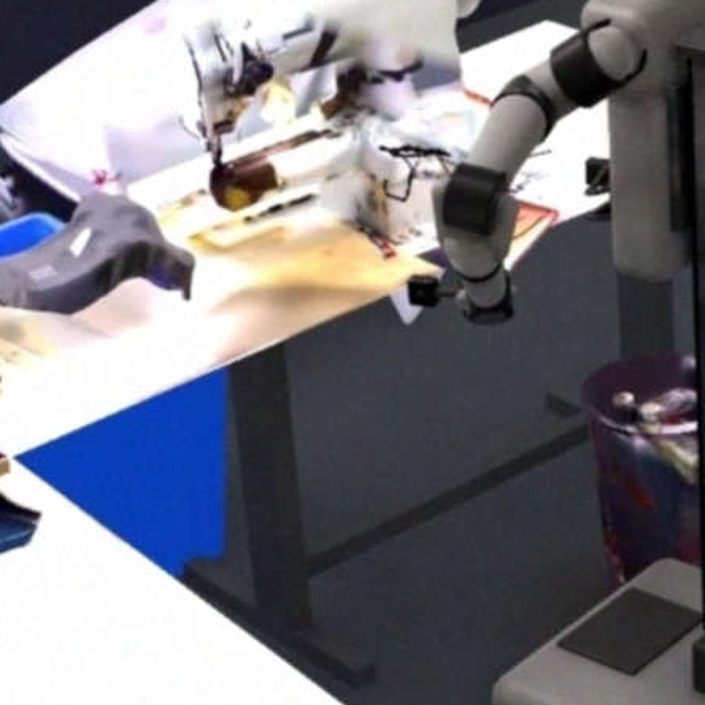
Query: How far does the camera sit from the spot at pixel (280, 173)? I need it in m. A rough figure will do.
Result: ~4.1 metres
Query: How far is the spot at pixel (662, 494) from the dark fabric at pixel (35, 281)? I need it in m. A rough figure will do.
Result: ~1.2 metres
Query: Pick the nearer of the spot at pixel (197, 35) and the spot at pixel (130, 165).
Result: the spot at pixel (197, 35)
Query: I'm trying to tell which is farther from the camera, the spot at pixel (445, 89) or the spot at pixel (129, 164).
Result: the spot at pixel (129, 164)
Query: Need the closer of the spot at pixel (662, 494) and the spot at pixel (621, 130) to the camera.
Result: the spot at pixel (621, 130)
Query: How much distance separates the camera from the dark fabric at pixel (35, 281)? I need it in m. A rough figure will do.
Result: ~3.9 metres
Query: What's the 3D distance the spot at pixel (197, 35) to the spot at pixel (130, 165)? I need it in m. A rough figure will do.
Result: ~1.3 metres
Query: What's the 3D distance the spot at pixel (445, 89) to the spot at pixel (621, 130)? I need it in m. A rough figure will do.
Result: ~0.5 metres
